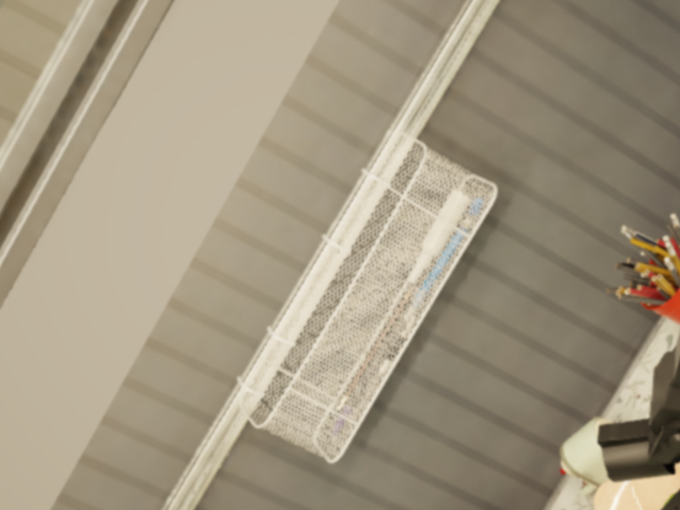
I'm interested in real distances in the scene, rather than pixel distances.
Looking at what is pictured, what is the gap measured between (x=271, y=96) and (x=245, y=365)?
3.829 ft

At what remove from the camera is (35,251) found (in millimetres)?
598

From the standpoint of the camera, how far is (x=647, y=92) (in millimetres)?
1806

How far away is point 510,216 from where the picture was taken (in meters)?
1.798

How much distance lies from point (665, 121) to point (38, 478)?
135.5 centimetres

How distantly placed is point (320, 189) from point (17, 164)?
1.137 metres

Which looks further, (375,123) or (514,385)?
(514,385)

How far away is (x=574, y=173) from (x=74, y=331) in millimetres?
1277

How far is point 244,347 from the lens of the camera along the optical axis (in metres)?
1.746

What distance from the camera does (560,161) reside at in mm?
1797

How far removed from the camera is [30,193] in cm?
60.1

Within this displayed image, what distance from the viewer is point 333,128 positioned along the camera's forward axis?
5.589 ft

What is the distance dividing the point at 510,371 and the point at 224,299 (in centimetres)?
40.8

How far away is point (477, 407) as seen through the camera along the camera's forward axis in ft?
6.095

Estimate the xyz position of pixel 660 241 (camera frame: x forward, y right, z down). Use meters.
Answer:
(1.693, 0.394, -0.017)

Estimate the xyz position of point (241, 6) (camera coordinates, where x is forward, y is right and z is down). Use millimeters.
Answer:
(596, -42, -105)

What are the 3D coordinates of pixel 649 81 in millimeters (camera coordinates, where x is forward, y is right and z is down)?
(1803, 404, -226)

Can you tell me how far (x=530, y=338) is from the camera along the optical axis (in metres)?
1.852

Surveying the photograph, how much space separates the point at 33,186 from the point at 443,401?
1.289 m
